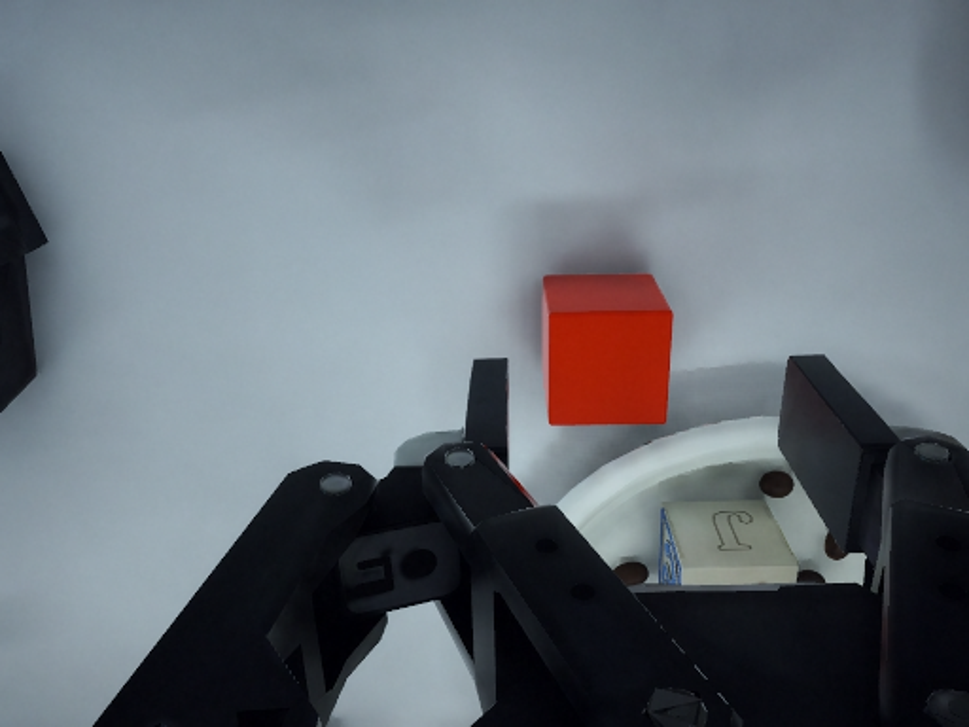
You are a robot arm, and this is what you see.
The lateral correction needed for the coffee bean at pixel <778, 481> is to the right.
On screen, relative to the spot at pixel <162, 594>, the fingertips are higher.
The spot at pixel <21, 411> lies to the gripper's left.
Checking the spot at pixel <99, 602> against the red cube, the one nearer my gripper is the red cube.
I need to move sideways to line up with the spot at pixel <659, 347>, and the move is 7 mm to the right.
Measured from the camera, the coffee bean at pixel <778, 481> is 230 mm away.
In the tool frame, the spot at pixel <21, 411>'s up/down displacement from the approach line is 34 mm down.
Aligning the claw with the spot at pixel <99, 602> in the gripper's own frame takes 159 mm to the left and 103 mm down.
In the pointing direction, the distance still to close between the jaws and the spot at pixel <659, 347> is 20 mm.
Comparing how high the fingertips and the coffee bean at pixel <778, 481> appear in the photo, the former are higher.
